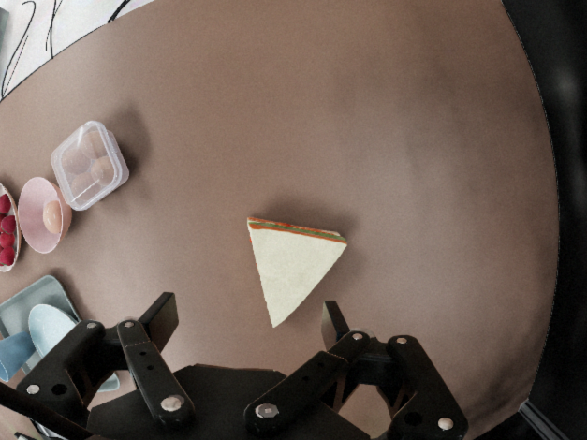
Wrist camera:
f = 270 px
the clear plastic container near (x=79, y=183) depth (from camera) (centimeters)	25.7
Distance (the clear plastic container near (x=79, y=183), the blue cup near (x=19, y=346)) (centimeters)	42.1
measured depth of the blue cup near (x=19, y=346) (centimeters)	29.3
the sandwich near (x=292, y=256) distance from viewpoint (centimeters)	30.8
